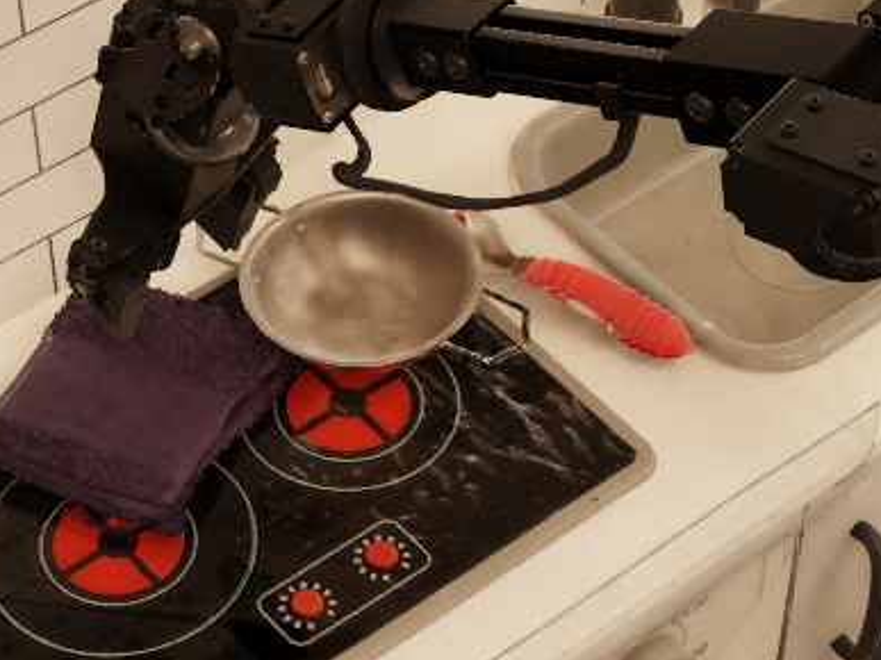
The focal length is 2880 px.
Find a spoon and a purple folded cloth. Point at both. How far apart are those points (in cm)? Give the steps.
Spoon: at (567, 276), depth ~ 121.3 cm
Purple folded cloth: at (169, 424), depth ~ 114.4 cm
Gap across the image ~ 17.1 cm
Depth gap = 121.3 - 114.4 = 6.9 cm
Straight-line distance = sqrt(gap across the image**2 + depth gap**2) = sqrt(17.1**2 + 6.9**2) = 18.4 cm
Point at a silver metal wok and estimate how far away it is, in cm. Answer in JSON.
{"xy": [408, 269], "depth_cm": 122.5}
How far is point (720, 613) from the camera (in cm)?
118.9
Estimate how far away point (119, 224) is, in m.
1.02
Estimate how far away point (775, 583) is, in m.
1.21
